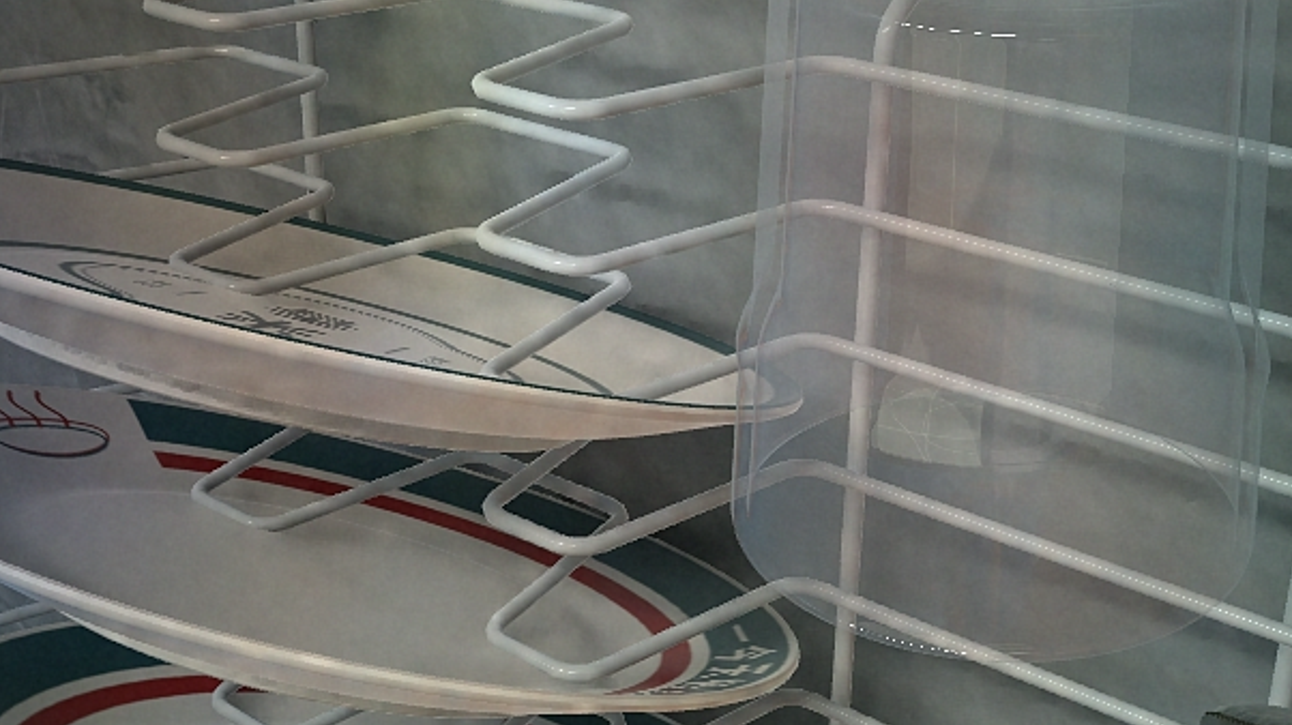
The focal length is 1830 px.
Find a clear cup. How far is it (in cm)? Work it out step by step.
Pixel: (923, 168)
Edge pixels: (755, 250), (1259, 295)
Span in pixels = √((1259 − 755)² + (295 − 250)²) = 506 px
True span ≈ 6.5 cm
Depth = focal length × true span ÷ span in pixels = 1830 × 6.5 ÷ 506 = 23.5 cm
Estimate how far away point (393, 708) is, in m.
0.297
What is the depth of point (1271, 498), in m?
0.313
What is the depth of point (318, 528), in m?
0.377
